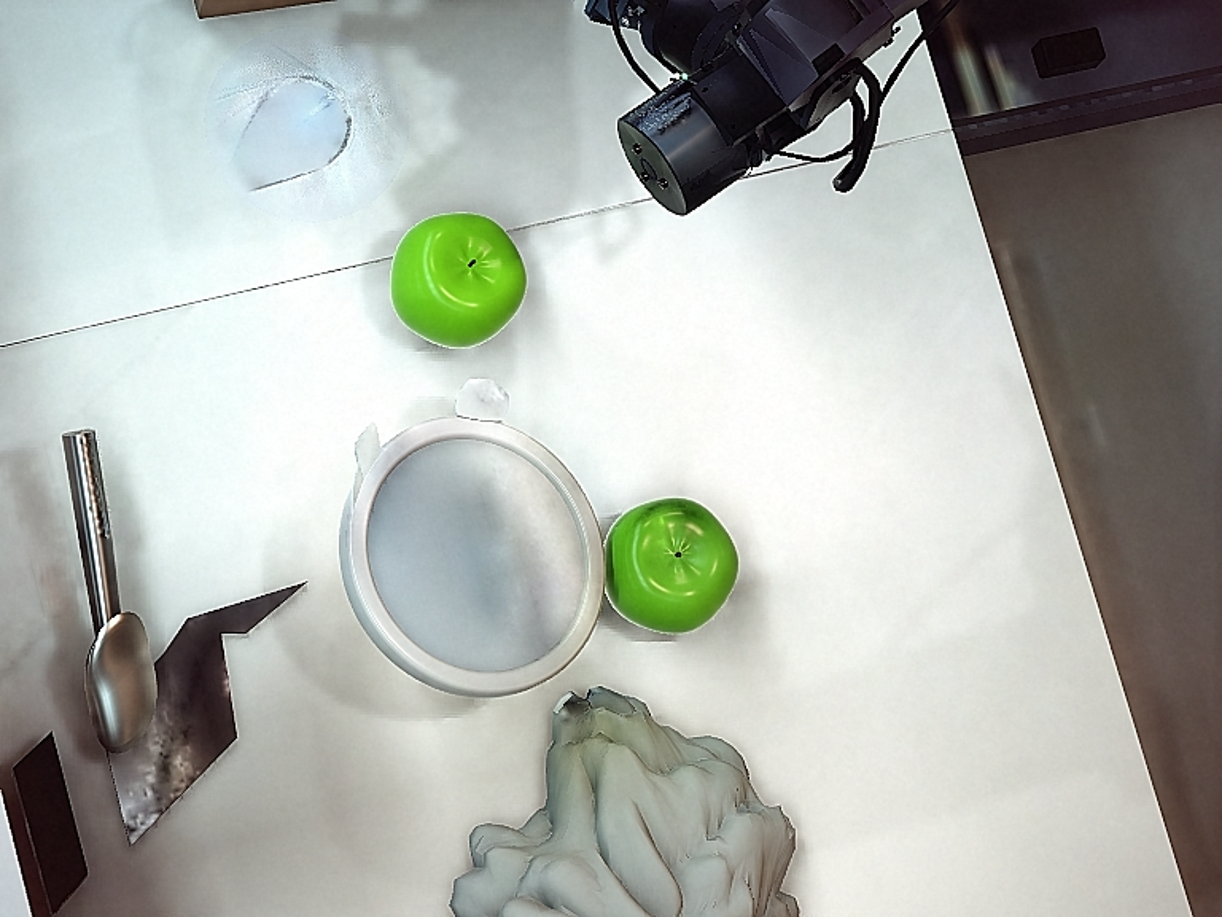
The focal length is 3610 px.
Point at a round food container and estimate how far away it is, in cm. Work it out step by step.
Location: (349, 540)
Edge pixels: (373, 459), (573, 658)
Size in the image = √((573 − 373)² + (658 − 459)²) = 282 px
Real size ≈ 16.1 cm
Distance = focal length × real size / size in the image = 3610 × 16.1 / 282 = 206.1 cm
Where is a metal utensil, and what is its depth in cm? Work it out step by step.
Location: (110, 674)
Edge pixels: (88, 428), (128, 749)
Size in the image = √((128 − 88)² + (749 − 428)²) = 323 px
Real size ≈ 18.4 cm
Distance = focal length × real size / size in the image = 3610 × 18.4 / 323 = 205.6 cm
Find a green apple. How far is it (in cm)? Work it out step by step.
Location: (678, 577)
Edge pixels: (668, 498), (673, 633)
Size in the image = √((673 − 668)² + (633 − 498)²) = 135 px
Real size ≈ 7.9 cm
Distance = focal length × real size / size in the image = 3610 × 7.9 / 135 = 211.3 cm
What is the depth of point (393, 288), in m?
2.118
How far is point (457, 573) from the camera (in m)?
2.042
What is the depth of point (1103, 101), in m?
2.973
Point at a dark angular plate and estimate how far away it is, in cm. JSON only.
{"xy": [202, 723], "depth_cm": 208.6}
